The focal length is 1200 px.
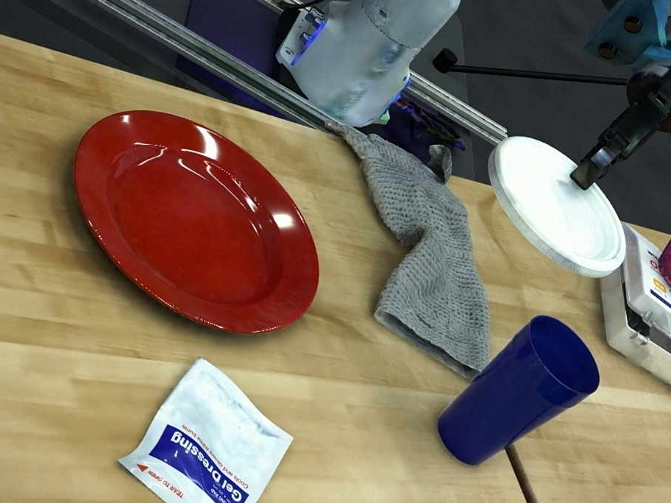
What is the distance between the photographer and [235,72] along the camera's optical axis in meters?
1.538

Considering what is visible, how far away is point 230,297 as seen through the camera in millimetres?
1102

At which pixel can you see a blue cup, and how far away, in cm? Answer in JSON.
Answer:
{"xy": [493, 413], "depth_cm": 111.2}

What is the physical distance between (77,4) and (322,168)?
1.360 feet

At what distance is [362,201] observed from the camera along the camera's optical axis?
1.344 metres

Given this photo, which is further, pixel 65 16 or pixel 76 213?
pixel 65 16

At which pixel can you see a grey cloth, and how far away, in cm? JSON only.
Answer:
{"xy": [447, 317], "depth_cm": 127.6}

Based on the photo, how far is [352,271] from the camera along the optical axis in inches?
49.11

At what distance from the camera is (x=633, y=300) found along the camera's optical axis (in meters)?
1.451

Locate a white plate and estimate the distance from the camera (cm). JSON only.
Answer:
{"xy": [577, 229], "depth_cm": 109.8}

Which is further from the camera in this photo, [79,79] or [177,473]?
[79,79]

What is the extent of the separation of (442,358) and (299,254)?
195 millimetres

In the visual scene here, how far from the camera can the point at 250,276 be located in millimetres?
1138

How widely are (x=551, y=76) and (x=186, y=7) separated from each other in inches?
26.70

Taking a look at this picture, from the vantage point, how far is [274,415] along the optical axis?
104.4cm

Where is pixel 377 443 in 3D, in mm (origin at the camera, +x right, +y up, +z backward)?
(38, -176, -1102)

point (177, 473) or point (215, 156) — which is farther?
point (215, 156)

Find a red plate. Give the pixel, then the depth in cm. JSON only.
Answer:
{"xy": [180, 226], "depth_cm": 111.8}

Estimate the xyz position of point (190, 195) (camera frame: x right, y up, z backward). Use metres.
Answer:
(-0.140, 0.053, -1.156)

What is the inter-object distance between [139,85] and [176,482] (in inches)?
18.47

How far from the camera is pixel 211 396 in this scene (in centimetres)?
99.8
